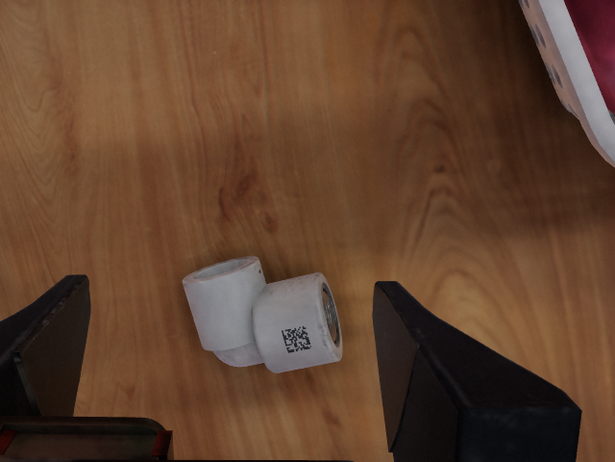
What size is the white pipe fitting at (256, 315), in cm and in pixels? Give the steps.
Physical size ≈ 6.1 cm
Opposite edges: (196, 327), (334, 300)
Size in the image = √((334 - 196)² + (327 - 300)²) = 141 px
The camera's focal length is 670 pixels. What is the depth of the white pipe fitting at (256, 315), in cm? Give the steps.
Depth = focal length · physical size / size in the image = 670 · 6.1 / 141 = 29.0 cm
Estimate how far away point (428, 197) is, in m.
0.279
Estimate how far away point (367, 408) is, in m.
0.308
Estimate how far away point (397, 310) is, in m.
0.177
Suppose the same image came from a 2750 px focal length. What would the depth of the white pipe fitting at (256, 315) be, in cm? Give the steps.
Depth = focal length · physical size / size in the image = 2750 · 6.1 / 141 = 119.0 cm
